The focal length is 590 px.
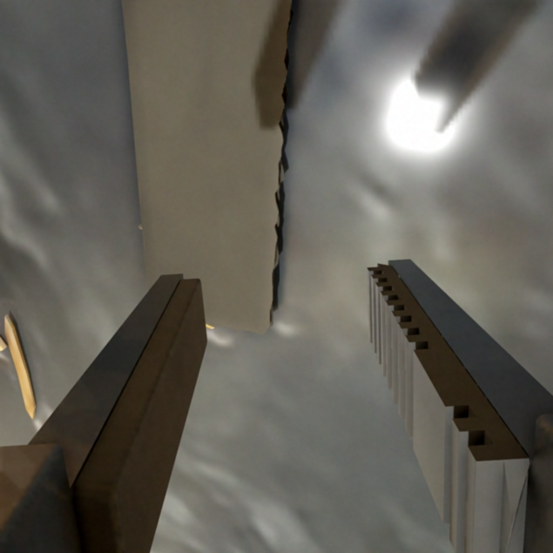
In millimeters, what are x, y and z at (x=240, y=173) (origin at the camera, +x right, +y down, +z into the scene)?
(-8, -24, 137)

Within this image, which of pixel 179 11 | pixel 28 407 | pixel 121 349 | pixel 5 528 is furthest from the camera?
pixel 28 407

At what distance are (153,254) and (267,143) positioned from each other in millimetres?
45

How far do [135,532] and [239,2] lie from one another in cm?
10.2

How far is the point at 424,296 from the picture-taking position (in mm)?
77

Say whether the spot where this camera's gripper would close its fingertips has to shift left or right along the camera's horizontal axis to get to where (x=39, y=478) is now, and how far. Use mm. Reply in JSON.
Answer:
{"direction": "left", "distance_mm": 17}

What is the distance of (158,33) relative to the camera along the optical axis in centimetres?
12.4

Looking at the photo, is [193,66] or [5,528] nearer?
[5,528]

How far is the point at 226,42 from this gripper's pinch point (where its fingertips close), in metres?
0.061

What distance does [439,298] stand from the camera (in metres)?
0.076

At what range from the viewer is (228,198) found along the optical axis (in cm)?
14.1

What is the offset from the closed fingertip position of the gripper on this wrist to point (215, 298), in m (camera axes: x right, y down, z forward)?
(-0.018, 0.001, 0.062)

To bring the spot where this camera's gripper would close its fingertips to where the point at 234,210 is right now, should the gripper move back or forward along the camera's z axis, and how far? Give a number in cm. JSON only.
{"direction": "forward", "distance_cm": 4.7}

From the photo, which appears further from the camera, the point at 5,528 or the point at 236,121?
the point at 236,121

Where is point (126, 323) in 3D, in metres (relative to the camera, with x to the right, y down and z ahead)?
(-0.019, 0.006, 0.075)

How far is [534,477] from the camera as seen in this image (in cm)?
4.2

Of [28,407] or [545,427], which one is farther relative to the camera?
[28,407]

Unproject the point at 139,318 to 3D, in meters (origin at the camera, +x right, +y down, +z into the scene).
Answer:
(-0.018, 0.005, 0.076)

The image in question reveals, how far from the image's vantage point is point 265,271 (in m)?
0.151

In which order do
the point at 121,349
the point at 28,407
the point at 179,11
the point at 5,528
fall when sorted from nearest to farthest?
the point at 5,528
the point at 121,349
the point at 179,11
the point at 28,407

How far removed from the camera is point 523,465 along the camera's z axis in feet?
0.140

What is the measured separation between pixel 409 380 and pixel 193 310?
0.111 ft

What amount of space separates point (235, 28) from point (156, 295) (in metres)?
0.064

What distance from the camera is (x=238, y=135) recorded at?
0.435 feet

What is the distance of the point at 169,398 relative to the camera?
6.4 cm
